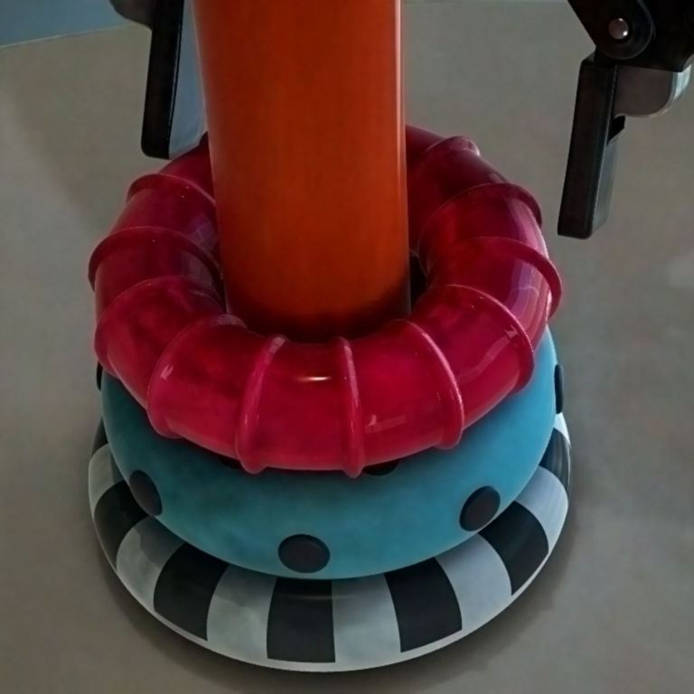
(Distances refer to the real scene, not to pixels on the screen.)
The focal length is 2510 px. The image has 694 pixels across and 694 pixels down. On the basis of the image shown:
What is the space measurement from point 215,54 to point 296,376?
6.5 centimetres

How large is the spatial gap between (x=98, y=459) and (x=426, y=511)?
0.277 feet

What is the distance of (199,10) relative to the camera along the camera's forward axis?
17.79 inches

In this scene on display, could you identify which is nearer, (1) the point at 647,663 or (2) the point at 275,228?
(2) the point at 275,228

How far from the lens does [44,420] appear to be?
58.5cm

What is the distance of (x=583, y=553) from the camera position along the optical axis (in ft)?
1.804

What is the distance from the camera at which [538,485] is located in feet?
1.746

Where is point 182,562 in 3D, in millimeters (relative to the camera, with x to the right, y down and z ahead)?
(-34, 45, 521)

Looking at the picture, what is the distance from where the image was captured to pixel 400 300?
1.656ft

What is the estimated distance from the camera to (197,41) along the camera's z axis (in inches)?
18.18

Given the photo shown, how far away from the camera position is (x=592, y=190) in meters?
0.513

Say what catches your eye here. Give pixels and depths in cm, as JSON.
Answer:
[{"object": "red ring", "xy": [318, 413], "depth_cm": 47.7}]

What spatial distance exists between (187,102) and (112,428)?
0.249ft

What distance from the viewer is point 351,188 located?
472 millimetres

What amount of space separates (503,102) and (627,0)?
16.0 centimetres

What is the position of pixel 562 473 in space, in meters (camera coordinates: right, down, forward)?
(0.046, 0.027, 0.539)

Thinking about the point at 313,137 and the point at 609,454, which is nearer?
the point at 313,137

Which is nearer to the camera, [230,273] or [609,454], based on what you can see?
[230,273]
